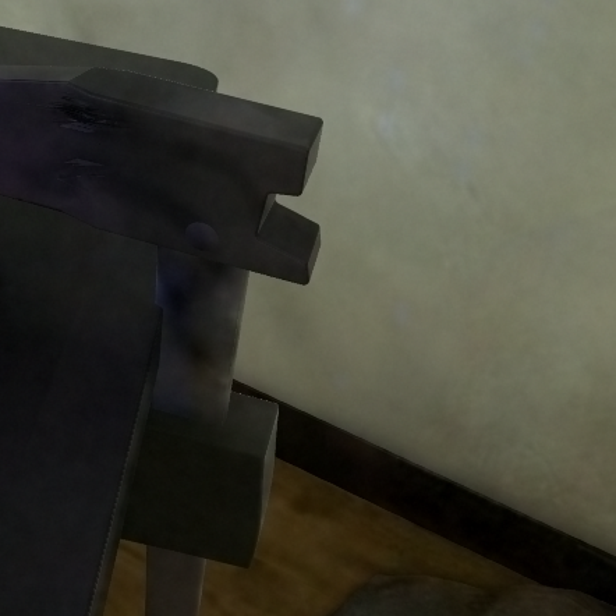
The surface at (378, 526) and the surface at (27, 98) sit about 0.958 m from each other.
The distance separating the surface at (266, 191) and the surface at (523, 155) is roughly 0.596 m.
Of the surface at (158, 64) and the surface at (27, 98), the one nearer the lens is the surface at (27, 98).
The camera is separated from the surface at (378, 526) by 0.966 m.
